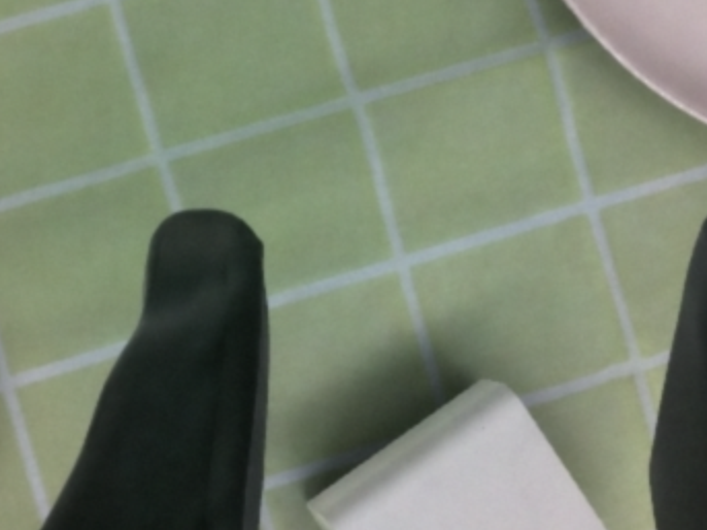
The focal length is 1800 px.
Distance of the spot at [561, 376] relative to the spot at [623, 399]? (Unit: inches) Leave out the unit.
0.6
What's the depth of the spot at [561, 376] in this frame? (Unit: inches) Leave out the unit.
17.0
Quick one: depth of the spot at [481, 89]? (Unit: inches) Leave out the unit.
16.7
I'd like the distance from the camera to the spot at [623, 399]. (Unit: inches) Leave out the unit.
17.1
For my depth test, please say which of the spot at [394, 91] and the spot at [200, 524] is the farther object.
spot at [394, 91]
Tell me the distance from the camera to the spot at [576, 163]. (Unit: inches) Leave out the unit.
17.0
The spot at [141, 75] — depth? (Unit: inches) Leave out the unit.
16.2
